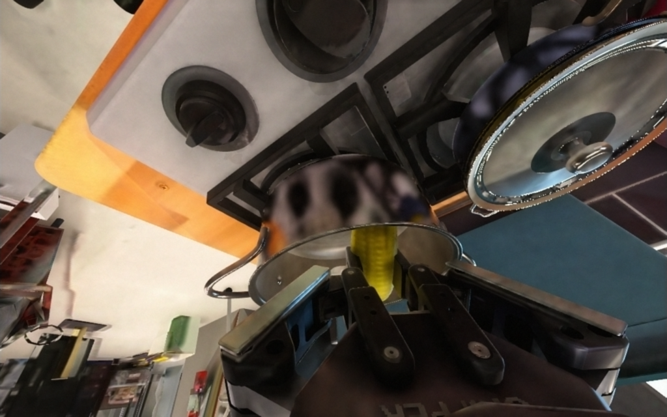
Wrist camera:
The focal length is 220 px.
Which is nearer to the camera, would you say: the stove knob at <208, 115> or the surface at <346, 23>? the surface at <346, 23>
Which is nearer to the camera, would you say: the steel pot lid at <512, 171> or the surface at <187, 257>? the steel pot lid at <512, 171>
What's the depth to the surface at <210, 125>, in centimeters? 11.5 centimeters
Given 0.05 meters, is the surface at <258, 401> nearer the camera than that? no
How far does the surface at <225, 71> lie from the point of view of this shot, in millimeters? 116 millimeters
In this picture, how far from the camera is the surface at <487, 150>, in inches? 4.3 inches
